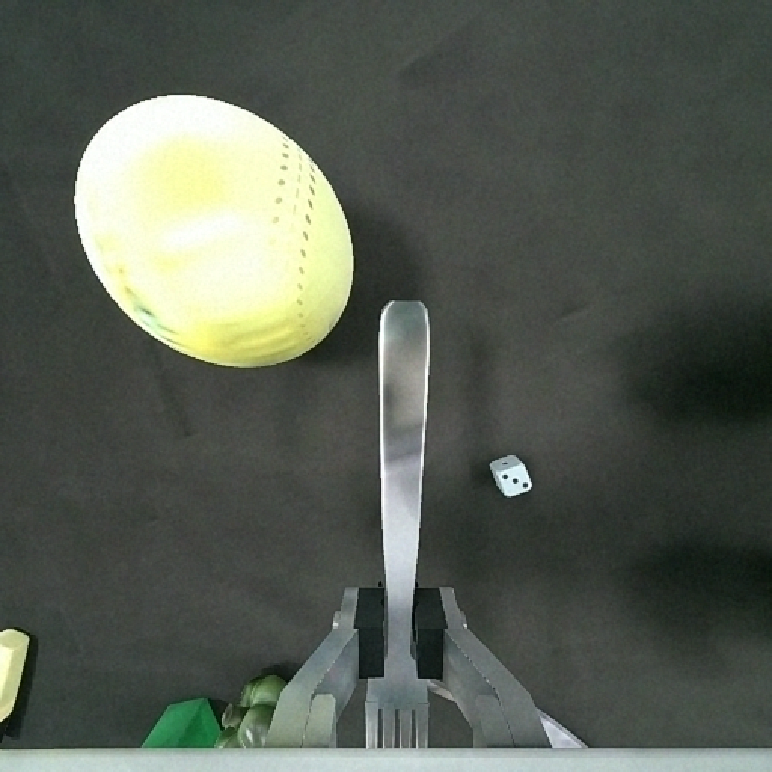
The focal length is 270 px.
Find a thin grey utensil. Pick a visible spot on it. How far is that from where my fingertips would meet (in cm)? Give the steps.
Where the fingertips would meet: at (398, 600), depth ≈ 10.1 cm
Thin grey utensil: at (398, 457), depth ≈ 9.0 cm
Forward = object depth - fingertip depth = 9.0 - 10.1 = -1.1 cm
Right of the fingertips ≈ 0.0 cm
Down from the fingertips ≈ -5.7 cm
Total distance = sqrt(forward^2 + right^2 + down^2) = sqrt((-1.1)^2 + 0.0^2 + (-5.7)^2) = 5.8 cm
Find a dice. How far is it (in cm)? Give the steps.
Position in the image: (517, 483)
Edge pixels: (496, 481), (525, 470)
Size in the image = sqrt((525 - 496)^2 + (481 - 470)^2) = 31 px
Real size ≈ 1.7 cm
Depth = focal length * real size / size in the image = 270 * 1.7 / 31 = 14.8 cm
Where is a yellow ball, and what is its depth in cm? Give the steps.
Position in the image: (272, 269)
Edge pixels: (129, 315), (298, 147)
Size in the image = sqrt((298 - 129)^2 + (315 - 147)^2) = 238 px
Real size ≈ 7.6 cm
Depth = focal length * real size / size in the image = 270 * 7.6 / 238 = 8.6 cm
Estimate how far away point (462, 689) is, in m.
0.076
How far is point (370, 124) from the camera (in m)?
0.149
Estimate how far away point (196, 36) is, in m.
0.150
